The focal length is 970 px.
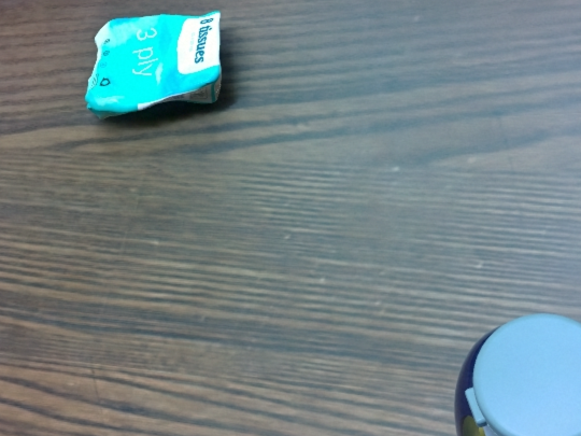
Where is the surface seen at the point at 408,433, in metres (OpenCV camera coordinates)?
(0.044, 0.081, 0.366)

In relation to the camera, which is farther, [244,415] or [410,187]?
[410,187]

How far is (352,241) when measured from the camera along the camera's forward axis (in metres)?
0.411

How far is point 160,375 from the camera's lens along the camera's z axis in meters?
0.405

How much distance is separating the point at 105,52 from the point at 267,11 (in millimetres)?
83

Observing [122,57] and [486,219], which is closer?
[486,219]

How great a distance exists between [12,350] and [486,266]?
210 millimetres

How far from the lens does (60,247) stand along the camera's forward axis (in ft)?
1.475

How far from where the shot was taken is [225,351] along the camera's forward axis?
0.402 m

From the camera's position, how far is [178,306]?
0.418 m

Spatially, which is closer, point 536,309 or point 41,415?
point 536,309

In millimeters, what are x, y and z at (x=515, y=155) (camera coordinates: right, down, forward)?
(96, -27, 411)

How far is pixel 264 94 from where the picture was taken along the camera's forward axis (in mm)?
462

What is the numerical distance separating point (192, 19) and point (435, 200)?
5.91 inches

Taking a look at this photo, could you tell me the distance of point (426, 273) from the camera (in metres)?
0.395

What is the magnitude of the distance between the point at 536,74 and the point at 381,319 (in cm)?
13.2

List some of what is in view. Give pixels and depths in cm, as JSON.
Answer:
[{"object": "small turquoise tissue pack", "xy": [183, 62], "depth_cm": 44.9}]

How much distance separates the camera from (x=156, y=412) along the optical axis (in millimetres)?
397
